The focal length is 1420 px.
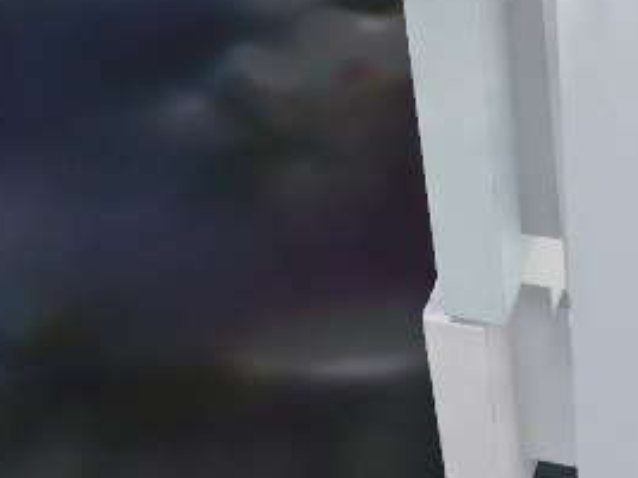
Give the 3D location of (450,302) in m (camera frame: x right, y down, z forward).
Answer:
(0.046, 0.022, 0.496)

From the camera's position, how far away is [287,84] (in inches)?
40.94

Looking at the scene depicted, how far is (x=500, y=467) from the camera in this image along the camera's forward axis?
555mm

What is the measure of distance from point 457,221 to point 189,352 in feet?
1.350

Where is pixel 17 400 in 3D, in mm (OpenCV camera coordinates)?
(-176, 95, 847)

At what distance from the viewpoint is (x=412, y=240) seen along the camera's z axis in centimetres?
89.8

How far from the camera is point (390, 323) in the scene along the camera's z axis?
84.7 centimetres

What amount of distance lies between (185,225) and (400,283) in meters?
0.158

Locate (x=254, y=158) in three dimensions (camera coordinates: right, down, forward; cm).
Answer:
(-4.4, -5.5, 98.2)

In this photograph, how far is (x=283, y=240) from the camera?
0.916 metres

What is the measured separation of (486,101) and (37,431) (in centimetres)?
47.4

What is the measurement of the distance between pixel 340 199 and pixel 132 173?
153 millimetres

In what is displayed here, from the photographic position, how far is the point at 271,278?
891 millimetres

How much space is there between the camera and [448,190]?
18.13 inches

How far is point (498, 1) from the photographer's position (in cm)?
42.7

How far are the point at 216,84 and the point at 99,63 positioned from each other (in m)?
0.103

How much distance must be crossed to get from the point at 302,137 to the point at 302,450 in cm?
27.9

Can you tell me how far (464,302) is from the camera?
1.618ft
